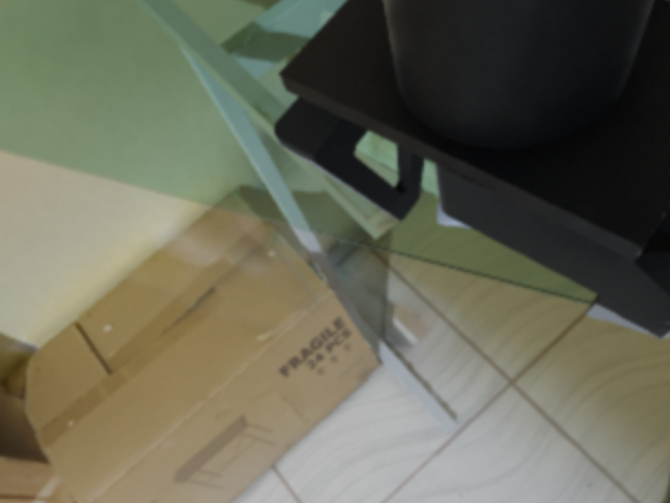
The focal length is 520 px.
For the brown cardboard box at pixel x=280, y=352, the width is 43 centimeters.
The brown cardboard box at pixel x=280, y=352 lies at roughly 73 centimeters from the camera.
